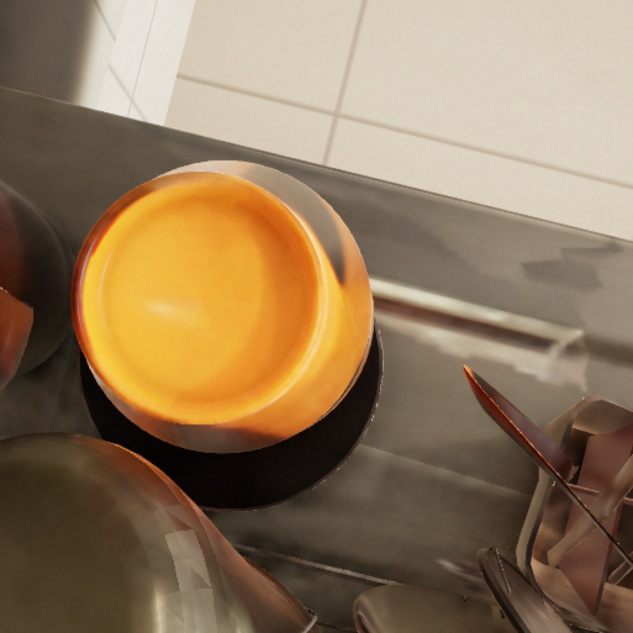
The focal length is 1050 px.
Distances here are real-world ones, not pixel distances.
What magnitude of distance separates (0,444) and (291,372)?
111 mm

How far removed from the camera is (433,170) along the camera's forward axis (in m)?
1.49

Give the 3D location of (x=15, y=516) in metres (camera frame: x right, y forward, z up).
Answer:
(-0.101, 0.356, -0.067)

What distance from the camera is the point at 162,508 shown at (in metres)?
0.34

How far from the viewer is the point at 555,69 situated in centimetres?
149.7

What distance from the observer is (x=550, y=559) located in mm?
556

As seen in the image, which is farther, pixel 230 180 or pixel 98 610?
pixel 230 180

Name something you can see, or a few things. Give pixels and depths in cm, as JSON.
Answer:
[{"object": "orange bowl", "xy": [260, 304], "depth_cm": 39.3}]

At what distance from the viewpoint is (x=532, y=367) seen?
22.88 inches

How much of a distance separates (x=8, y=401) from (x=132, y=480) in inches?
9.96

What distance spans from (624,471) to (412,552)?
173mm

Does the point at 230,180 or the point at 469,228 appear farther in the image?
the point at 469,228

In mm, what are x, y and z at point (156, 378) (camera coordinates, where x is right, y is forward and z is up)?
(-60, 393, -23)

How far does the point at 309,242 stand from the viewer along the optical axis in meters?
0.38

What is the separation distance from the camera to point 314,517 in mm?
574

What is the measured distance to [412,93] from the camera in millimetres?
1499

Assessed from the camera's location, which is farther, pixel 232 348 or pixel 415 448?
pixel 415 448

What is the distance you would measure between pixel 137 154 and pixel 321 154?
36.20 inches
